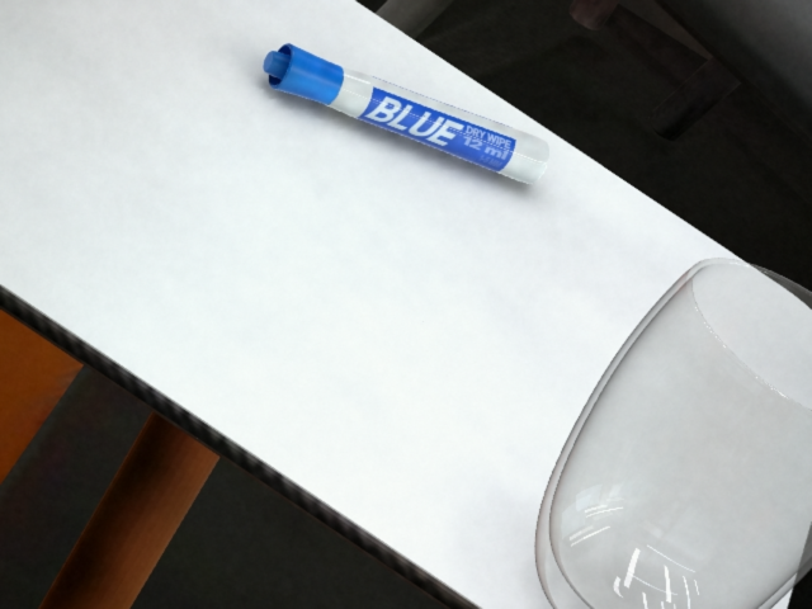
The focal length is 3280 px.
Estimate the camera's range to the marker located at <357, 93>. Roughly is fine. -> 123 cm
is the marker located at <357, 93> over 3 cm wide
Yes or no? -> no
